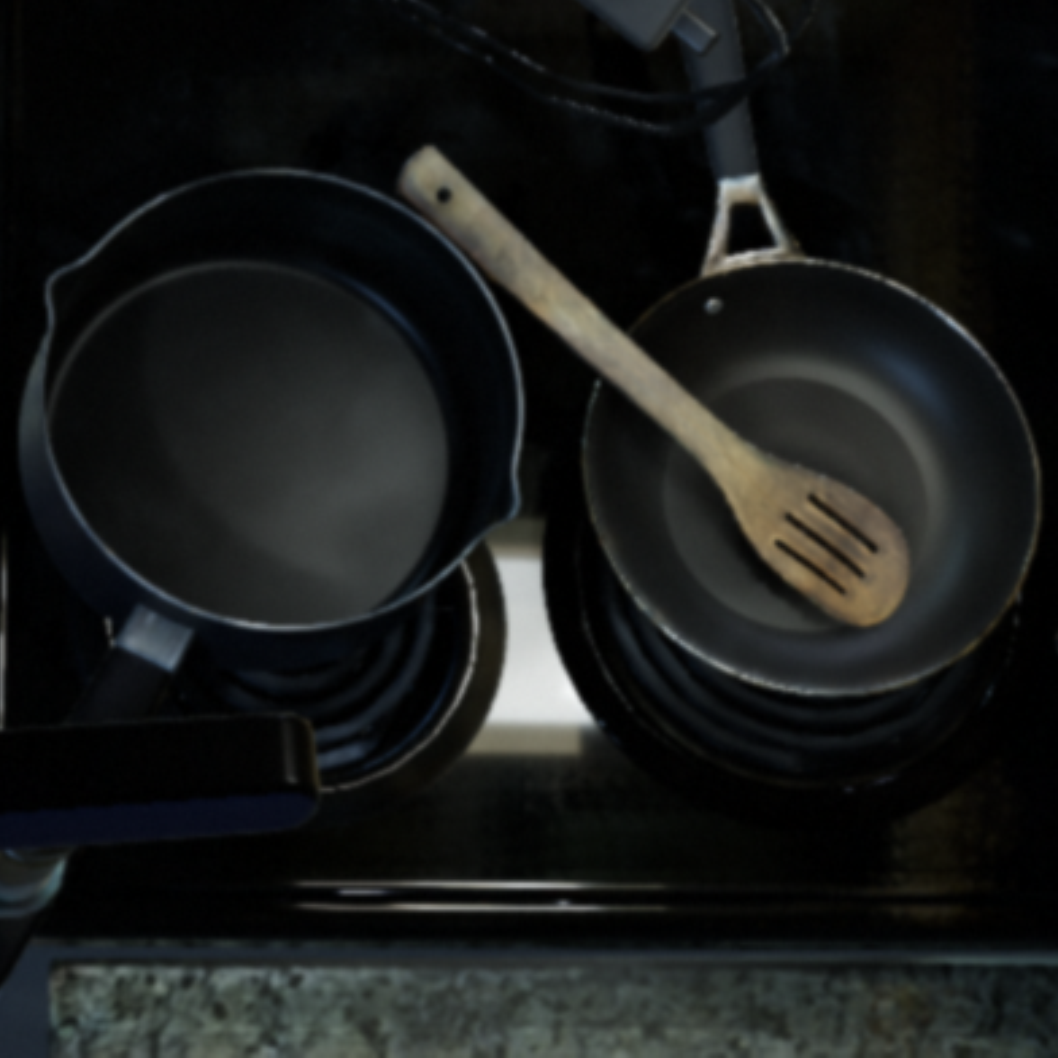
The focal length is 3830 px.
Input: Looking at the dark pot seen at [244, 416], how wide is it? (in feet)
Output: 0.7 feet.
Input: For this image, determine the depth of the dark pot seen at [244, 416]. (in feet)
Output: 5.6 feet.
